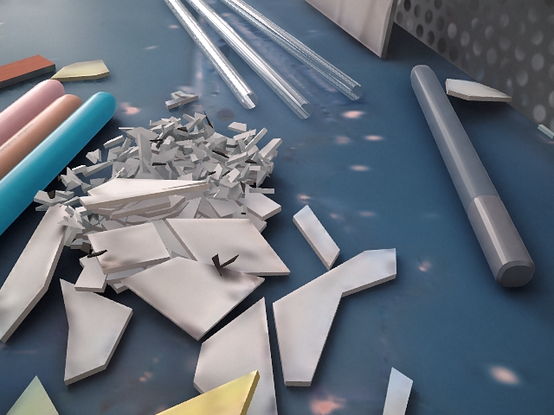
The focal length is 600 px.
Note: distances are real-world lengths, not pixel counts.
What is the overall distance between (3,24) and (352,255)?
0.817 ft

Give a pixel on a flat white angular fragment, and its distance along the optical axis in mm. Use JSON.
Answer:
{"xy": [214, 294], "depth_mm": 168}

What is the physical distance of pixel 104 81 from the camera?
11.12 inches

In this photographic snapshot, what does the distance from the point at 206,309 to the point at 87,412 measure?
0.130ft

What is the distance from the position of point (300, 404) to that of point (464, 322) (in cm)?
5.6

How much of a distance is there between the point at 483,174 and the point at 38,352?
0.155m

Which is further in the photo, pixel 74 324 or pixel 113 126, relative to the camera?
pixel 113 126

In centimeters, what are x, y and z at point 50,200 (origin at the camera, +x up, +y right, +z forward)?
(0.2, -7.1, 19.0)

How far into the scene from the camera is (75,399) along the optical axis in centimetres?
14.9

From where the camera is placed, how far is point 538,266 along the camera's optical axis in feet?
0.638

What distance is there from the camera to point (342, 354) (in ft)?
0.535

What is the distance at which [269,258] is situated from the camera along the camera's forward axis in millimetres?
184

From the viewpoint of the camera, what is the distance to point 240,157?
0.209 meters

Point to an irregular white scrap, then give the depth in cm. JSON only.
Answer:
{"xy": [292, 321], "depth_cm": 16.8}

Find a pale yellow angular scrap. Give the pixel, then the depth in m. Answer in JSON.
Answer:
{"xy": [76, 71], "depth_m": 0.284}

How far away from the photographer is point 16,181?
0.198 m

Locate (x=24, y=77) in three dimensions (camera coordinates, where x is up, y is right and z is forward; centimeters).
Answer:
(6.0, -11.6, 27.7)

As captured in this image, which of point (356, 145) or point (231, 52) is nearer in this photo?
point (356, 145)

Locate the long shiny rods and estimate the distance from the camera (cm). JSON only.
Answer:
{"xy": [194, 29], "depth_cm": 31.7}

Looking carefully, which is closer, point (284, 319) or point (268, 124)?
point (284, 319)

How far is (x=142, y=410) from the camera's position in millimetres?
147
